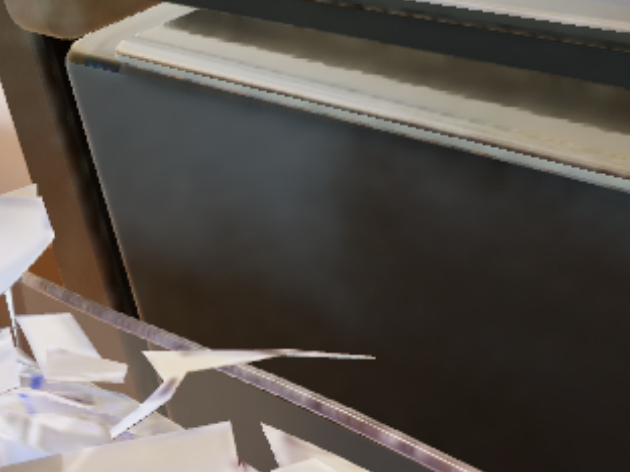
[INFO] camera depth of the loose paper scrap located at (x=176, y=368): 26 centimeters.
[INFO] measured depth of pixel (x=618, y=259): 30 centimeters.
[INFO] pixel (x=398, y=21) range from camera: 35 centimeters.
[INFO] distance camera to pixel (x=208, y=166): 42 centimeters.
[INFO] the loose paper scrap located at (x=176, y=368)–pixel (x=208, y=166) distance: 16 centimeters.
